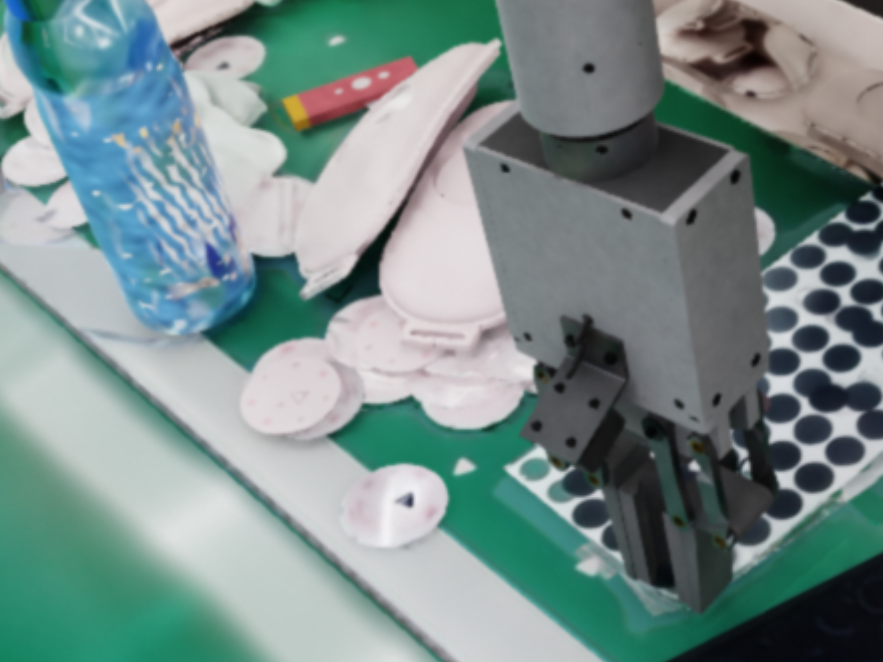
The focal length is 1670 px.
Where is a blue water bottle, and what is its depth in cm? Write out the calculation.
Pixel: (177, 243)
Endpoints: (72, 185), (202, 124)
Apparent size = sqrt((202 - 72)^2 + (185 - 124)^2) = 144 px
Physical size: about 6.8 cm
Depth = focal length * physical size / apparent size = 1670 * 6.8 / 144 = 78.9 cm
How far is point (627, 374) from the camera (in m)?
0.583
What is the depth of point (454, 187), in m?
0.850
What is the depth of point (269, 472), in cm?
79.6
